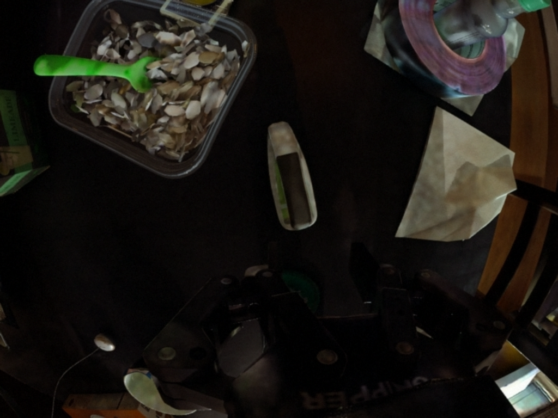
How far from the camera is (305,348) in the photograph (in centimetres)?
7.1

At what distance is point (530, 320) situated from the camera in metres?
0.426

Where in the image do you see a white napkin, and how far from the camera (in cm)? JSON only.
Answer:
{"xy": [462, 172], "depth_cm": 27.2}

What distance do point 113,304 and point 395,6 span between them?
50.1 cm

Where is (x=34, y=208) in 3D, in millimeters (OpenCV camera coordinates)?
(-352, -1, 271)

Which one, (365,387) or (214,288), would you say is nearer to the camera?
(365,387)

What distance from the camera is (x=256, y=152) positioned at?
26.9cm

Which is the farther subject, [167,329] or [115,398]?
[115,398]

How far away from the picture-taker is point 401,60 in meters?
0.228

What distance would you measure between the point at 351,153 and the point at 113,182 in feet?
0.888

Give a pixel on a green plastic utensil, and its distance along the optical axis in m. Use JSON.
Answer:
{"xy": [86, 66], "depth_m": 0.174}

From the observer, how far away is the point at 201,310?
92 millimetres

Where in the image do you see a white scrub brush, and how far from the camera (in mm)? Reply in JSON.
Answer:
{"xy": [295, 212], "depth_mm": 218}

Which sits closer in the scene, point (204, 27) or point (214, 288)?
point (214, 288)

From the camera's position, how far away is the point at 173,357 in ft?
0.223

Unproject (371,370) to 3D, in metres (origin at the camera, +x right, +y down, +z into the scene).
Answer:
(0.028, 0.049, 0.067)

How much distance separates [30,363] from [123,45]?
727 millimetres

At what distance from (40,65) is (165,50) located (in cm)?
13.1

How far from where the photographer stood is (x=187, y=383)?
0.221 ft

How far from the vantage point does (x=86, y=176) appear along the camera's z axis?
0.265 meters
